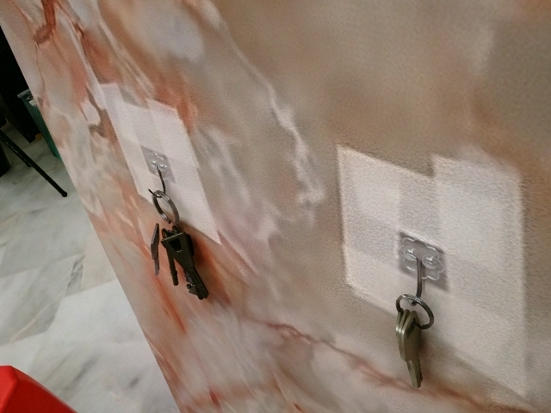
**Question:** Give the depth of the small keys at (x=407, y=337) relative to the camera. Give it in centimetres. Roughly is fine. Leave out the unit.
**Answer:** 26

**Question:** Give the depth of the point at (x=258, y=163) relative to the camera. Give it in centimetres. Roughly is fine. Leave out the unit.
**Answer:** 30

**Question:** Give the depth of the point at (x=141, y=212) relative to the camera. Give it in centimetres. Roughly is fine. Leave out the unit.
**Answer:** 47

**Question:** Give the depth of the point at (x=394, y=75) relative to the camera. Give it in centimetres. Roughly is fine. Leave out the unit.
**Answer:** 20

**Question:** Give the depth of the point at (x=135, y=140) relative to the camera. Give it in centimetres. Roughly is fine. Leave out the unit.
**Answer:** 40

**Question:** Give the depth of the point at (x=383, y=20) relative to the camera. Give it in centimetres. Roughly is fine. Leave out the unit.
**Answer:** 20

